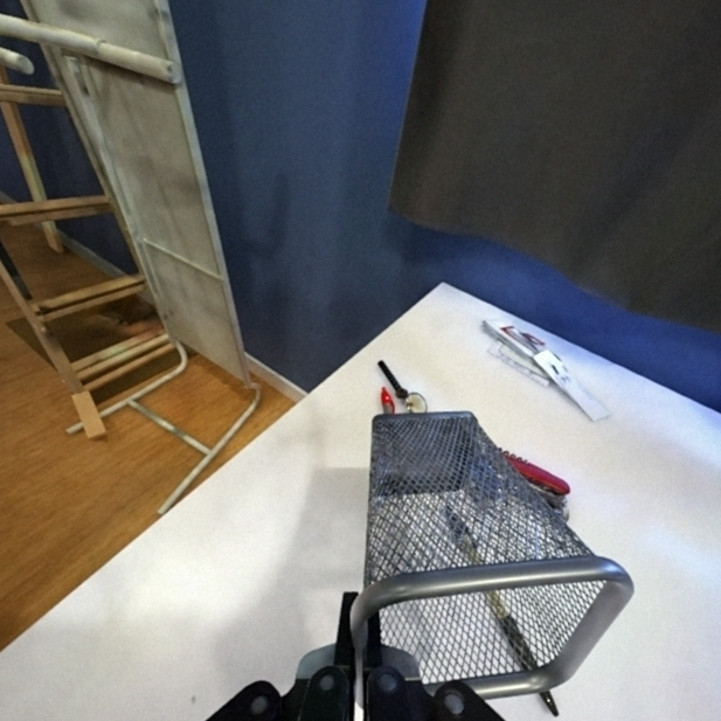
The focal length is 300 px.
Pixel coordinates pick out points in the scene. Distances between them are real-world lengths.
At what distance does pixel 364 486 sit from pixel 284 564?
0.093 metres

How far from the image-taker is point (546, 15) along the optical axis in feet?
1.187

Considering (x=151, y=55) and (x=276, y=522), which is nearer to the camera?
(x=276, y=522)

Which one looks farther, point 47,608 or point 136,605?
point 47,608

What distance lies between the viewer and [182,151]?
0.634 m

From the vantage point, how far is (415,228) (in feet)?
2.173

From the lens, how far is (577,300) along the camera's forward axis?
0.560m

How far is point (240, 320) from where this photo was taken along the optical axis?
1219mm

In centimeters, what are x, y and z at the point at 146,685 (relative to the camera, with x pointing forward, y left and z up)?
(18.6, 12.6, -19.3)

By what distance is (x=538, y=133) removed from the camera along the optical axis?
442mm

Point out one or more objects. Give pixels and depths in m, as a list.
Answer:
- mesh bin (393, 480): 0.223 m
- tall panel (113, 91): 0.654 m

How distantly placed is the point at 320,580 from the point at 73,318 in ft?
5.595

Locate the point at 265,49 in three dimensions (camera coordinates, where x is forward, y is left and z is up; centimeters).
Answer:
(65.2, 19.6, 66.0)

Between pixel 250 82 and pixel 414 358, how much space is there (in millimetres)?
757

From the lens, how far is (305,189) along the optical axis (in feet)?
2.515

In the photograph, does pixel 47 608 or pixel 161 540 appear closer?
pixel 161 540

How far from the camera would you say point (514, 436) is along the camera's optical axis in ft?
1.255

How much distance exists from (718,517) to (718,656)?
0.584 ft
